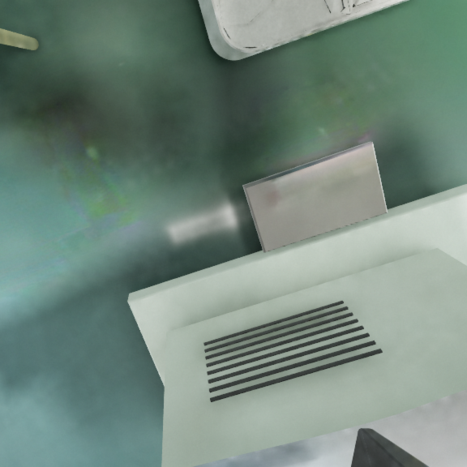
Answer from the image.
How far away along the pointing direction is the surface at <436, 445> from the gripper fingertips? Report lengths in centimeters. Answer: About 11.3 cm along the axis.
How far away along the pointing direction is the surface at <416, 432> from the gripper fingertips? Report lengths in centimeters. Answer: About 12.5 cm along the axis.
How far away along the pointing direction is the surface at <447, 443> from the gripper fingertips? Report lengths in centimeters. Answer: About 11.2 cm along the axis.
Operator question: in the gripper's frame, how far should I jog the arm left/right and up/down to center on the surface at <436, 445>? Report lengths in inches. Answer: You'd move 5.7 in right and 4.2 in down.
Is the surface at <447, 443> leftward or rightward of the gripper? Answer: Right, that's it.
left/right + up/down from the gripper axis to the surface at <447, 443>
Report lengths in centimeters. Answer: Move 15.1 cm right and 10.5 cm down.
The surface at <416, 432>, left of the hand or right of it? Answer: For the surface at <416, 432>, it's right.
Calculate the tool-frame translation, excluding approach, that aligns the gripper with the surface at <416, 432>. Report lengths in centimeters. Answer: You'd move 14.1 cm right and 10.9 cm down.
